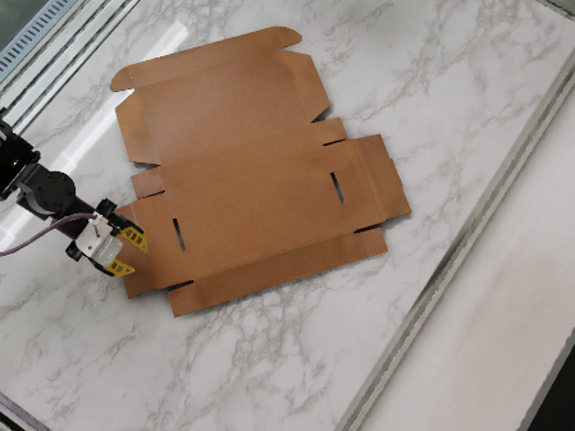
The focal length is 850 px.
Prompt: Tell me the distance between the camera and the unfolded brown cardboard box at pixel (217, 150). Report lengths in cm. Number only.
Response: 143

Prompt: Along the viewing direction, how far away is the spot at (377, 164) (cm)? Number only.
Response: 144

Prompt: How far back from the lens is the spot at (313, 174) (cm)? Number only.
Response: 142

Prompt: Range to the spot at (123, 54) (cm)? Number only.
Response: 150

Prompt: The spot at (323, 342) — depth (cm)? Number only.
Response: 134

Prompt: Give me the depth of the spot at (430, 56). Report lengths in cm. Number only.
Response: 153

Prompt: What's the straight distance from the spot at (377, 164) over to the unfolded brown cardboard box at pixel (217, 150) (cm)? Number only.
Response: 27

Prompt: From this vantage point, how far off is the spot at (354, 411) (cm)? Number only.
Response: 134

